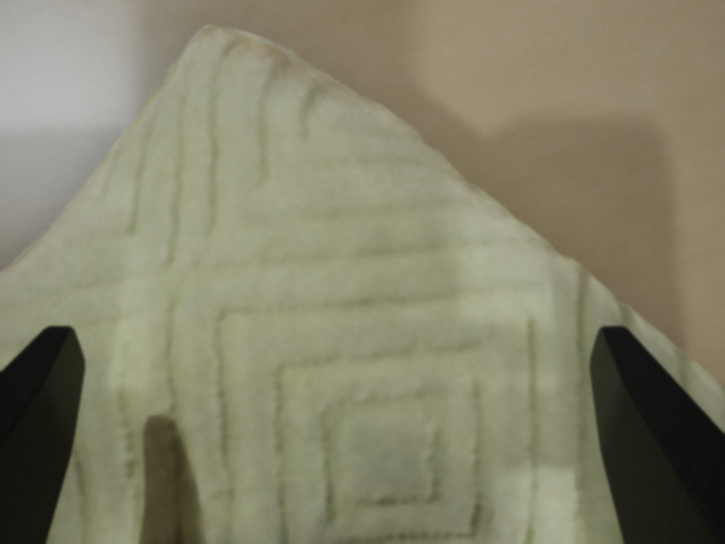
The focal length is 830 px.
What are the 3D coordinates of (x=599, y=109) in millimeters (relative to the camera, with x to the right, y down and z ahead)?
(69, -47, 240)

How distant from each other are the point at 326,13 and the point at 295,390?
0.412ft

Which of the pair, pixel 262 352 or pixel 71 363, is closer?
pixel 71 363

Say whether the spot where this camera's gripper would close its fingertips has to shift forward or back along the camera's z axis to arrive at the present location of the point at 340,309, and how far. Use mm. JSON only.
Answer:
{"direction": "forward", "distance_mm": 26}

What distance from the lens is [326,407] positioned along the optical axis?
0.163m

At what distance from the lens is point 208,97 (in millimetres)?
184

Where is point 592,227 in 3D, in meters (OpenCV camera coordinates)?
(0.065, -0.013, 0.232)

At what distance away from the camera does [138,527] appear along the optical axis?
0.166m

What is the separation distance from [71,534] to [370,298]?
0.076 meters

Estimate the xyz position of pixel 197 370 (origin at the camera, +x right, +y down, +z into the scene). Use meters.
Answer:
(-0.033, 0.019, 0.163)

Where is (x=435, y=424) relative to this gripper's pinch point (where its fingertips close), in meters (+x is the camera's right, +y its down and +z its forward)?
(0.019, 0.018, 0.024)

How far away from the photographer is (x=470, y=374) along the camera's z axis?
0.165 meters

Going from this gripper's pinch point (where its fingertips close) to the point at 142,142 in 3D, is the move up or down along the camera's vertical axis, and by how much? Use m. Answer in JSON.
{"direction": "up", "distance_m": 0.042}

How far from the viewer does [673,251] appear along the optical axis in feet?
0.762

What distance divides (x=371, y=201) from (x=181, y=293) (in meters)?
0.043

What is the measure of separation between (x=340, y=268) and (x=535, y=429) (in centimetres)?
5.1

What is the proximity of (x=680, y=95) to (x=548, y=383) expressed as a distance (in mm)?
122

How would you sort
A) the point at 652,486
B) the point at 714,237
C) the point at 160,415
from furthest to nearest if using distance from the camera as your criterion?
the point at 714,237, the point at 160,415, the point at 652,486

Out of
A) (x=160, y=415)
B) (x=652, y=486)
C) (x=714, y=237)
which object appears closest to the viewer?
(x=652, y=486)

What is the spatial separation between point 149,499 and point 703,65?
0.641 feet

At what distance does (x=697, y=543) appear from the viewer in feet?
0.343

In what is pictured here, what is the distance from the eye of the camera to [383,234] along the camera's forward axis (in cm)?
16.9

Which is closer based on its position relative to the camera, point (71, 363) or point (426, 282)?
point (71, 363)

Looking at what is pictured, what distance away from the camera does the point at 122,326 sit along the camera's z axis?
0.167m

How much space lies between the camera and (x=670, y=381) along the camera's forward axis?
12.3cm

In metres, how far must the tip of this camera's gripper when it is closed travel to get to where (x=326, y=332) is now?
0.025

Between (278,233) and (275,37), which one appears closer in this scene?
(278,233)
